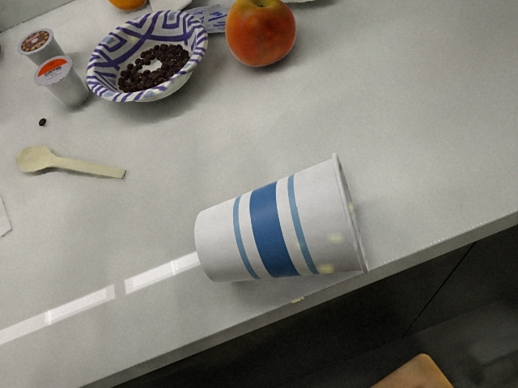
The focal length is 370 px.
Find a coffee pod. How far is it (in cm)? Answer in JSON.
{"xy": [76, 91], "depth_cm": 44.9}
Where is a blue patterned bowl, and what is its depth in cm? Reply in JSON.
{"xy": [172, 43], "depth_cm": 47.5}
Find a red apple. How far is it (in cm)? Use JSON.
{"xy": [254, 35], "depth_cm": 37.7}
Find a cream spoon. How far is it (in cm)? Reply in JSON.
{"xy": [26, 160], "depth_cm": 43.0}
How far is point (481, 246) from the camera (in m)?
0.39
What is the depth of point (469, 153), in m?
0.31
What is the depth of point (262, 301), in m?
0.29
